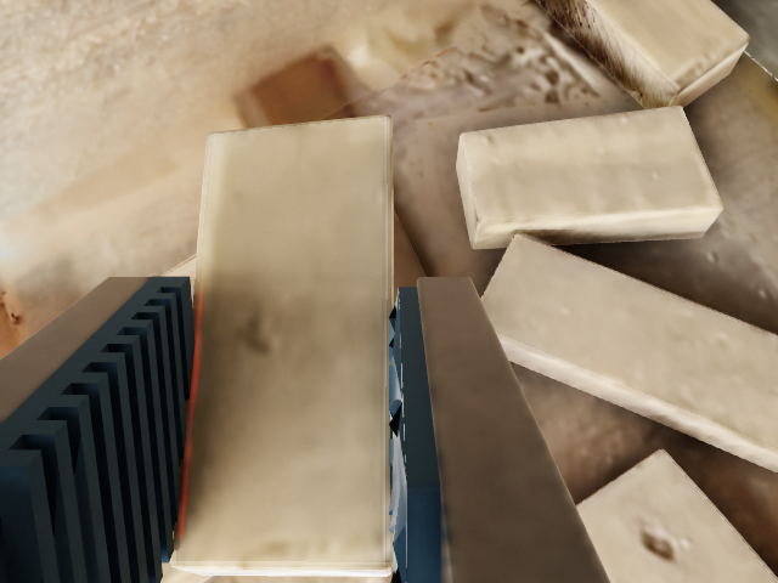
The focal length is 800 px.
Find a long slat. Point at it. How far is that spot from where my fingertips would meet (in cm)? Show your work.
Where the fingertips would meet: pixel (292, 380), depth ≈ 8.8 cm
Long slat: pixel (695, 389), depth ≈ 14.4 cm
Ahead = object depth − fingertip depth = 14.4 − 8.8 = 5.6 cm
Right of the fingertips ≈ 6.6 cm
Down from the fingertips ≈ 0.8 cm
Total distance = √(ahead² + right² + down²) = √(5.6² + 6.6² + 0.8²) = 8.7 cm
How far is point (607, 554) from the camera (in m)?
0.132
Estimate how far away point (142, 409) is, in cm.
6.8
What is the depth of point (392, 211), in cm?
9.3
